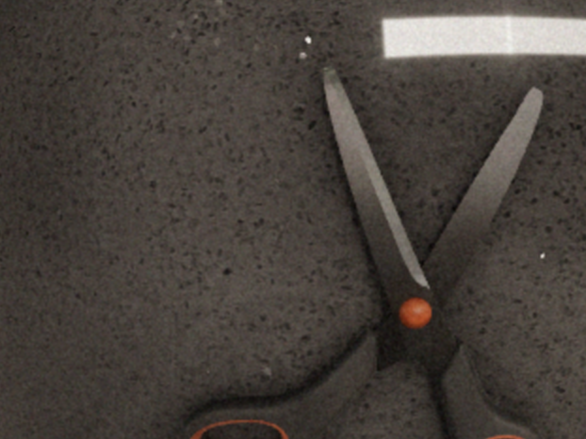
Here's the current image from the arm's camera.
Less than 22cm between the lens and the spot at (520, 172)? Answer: Yes.
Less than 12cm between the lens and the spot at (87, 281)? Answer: No.
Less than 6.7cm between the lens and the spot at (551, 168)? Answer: No.
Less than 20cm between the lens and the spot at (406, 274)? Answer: Yes.
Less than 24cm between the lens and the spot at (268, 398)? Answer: Yes.
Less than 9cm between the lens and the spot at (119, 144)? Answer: No.
